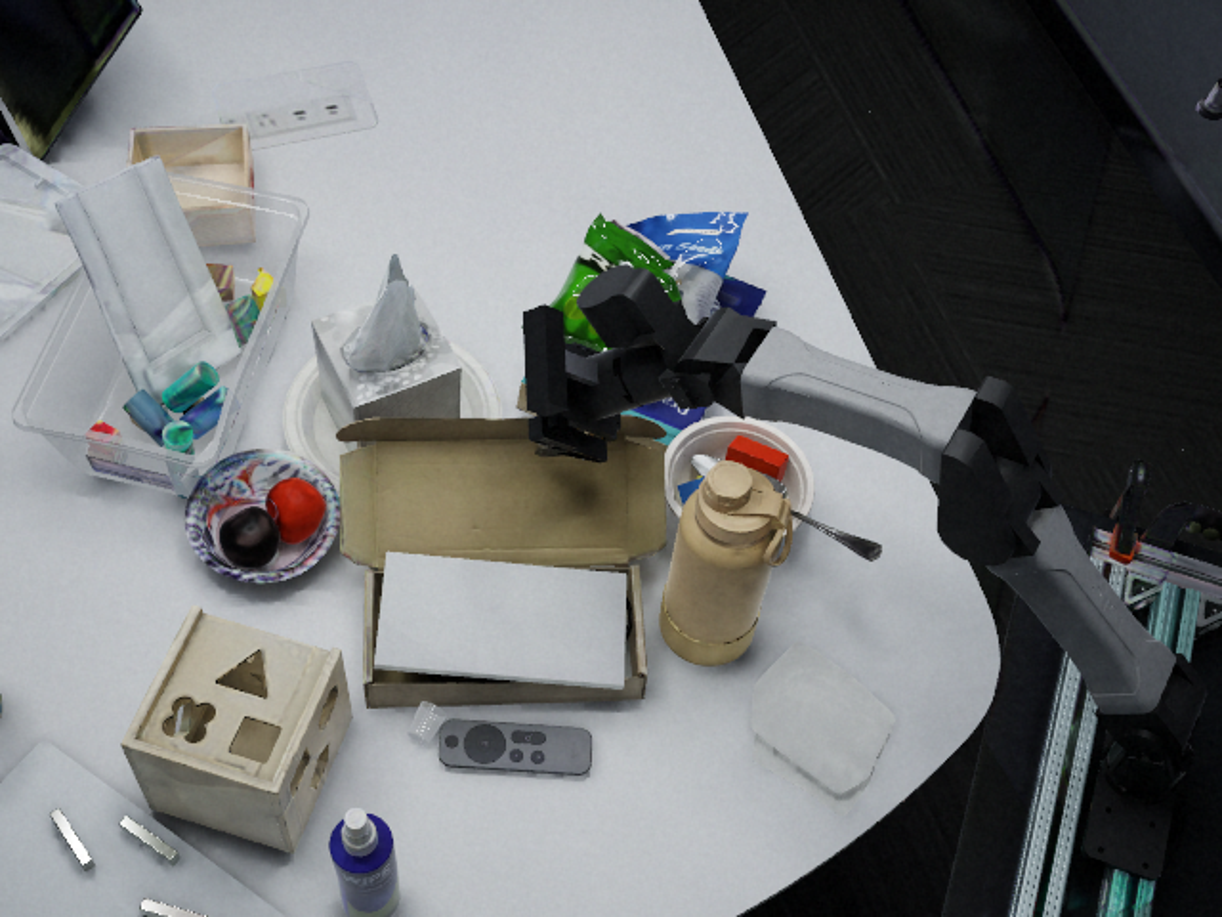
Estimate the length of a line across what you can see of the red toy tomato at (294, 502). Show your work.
Physical size ≈ 6.1 cm
Opposite edges: (283, 479), (311, 535)
Size in pixels = √((311 − 283)² + (535 − 479)²) = 63 px
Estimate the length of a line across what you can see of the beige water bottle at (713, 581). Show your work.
Physical size ≈ 8.9 cm
Opposite edges: (670, 570), (764, 594)
Size in pixels = √((764 − 670)² + (594 − 570)²) = 97 px
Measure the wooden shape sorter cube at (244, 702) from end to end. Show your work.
Physical size ≈ 18.4 cm
Opposite edges: (206, 826), (267, 632)
Size in pixels = √((267 − 206)² + (826 − 632)²) = 203 px
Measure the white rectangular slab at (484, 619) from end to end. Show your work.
Physical size ≈ 23.0 cm
Opposite edges: (380, 610), (626, 632)
Size in pixels = √((626 − 380)² + (632 − 610)²) = 247 px
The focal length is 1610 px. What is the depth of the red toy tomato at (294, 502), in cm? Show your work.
Depth = focal length × physical size / size in pixels = 1610 × 6.1 / 63 = 155.9 cm
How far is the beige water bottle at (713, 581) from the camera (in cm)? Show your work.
Depth = focal length × physical size / size in pixels = 1610 × 8.9 / 97 = 147.7 cm
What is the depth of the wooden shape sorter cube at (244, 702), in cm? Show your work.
Depth = focal length × physical size / size in pixels = 1610 × 18.4 / 203 = 145.9 cm
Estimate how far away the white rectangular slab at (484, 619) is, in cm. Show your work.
Depth = focal length × physical size / size in pixels = 1610 × 23.0 / 247 = 149.9 cm
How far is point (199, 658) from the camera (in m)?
1.381
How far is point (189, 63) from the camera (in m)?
1.956
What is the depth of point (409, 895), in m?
1.412
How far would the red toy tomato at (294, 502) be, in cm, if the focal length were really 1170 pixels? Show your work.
Depth = focal length × physical size / size in pixels = 1170 × 6.1 / 63 = 113.3 cm
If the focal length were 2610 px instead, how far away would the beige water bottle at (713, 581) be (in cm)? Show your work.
Depth = focal length × physical size / size in pixels = 2610 × 8.9 / 97 = 239.5 cm
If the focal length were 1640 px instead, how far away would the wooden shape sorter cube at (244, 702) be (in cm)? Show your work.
Depth = focal length × physical size / size in pixels = 1640 × 18.4 / 203 = 148.7 cm
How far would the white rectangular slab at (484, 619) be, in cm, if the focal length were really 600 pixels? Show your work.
Depth = focal length × physical size / size in pixels = 600 × 23.0 / 247 = 55.9 cm
